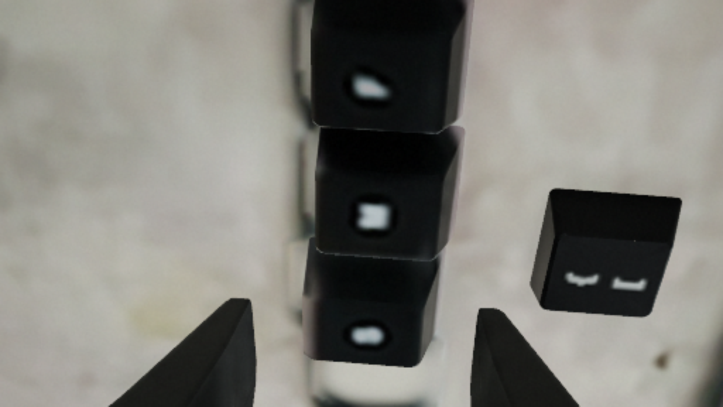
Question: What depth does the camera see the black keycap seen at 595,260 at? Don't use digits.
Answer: One hundred nine millimetres.

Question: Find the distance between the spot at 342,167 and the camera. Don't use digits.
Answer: One hundred three millimetres.

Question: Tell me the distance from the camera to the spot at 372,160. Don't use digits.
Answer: One hundred three millimetres.

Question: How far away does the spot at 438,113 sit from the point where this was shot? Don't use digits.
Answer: Ninety-eight millimetres.

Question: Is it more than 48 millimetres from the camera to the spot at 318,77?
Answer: Yes.

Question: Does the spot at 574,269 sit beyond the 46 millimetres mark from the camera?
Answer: Yes.

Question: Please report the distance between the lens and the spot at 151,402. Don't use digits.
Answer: Eighty-two millimetres.

